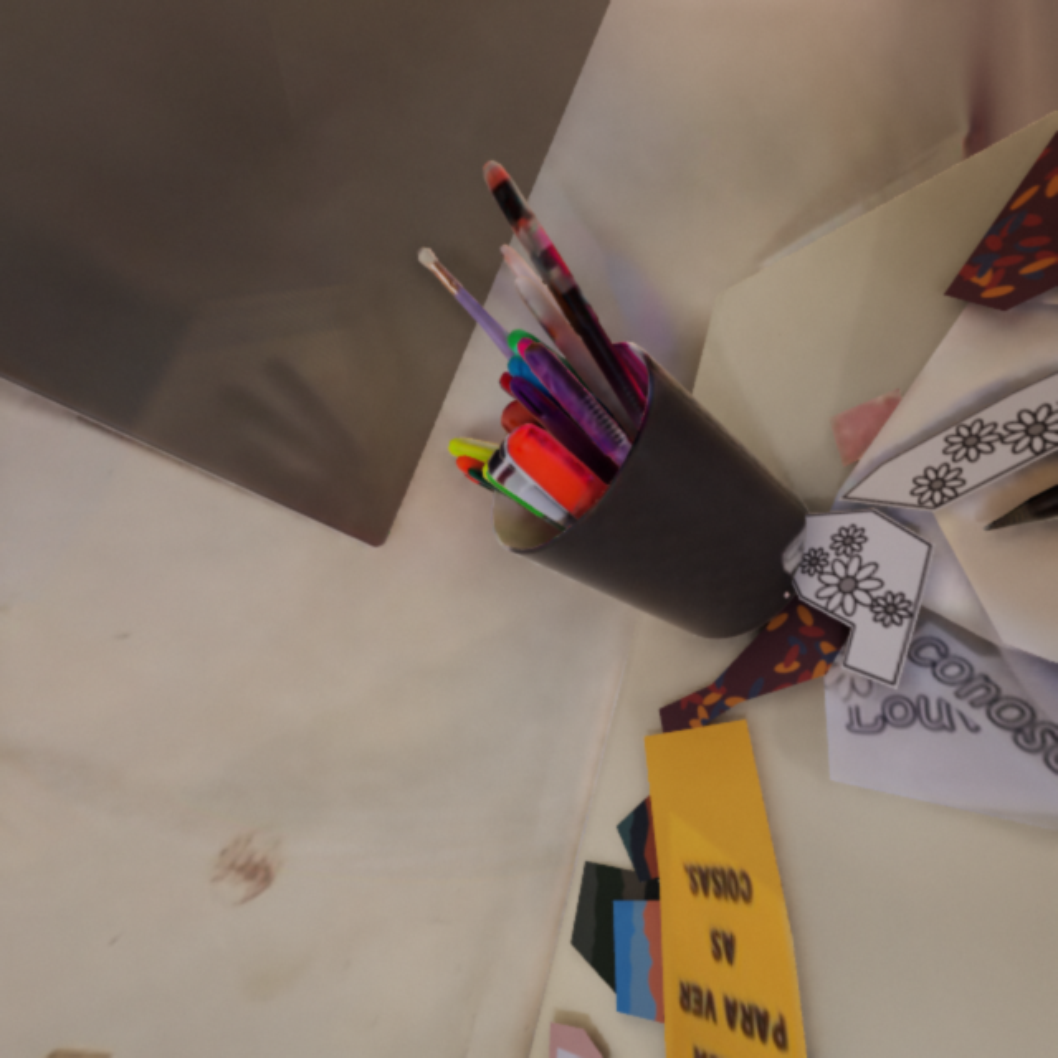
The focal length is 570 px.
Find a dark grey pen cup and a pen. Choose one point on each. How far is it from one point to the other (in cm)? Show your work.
Dark grey pen cup: at (714, 528), depth: about 19.4 cm
Pen: at (511, 195), depth: about 19.6 cm
Difference across the image: about 13.5 cm
Depth difference = 19.6 - 19.4 = 0.2 cm
Distance = sqrt(difference across the image^2 + depth difference^2) = sqrt(13.5^2 + 0.2^2) = 13.5 cm
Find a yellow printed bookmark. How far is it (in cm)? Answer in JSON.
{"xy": [711, 928], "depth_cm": 19.4}
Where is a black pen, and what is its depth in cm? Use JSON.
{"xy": [1047, 501], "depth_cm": 16.1}
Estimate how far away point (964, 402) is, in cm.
20.5
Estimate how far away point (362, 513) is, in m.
0.23
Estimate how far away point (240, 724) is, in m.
0.20
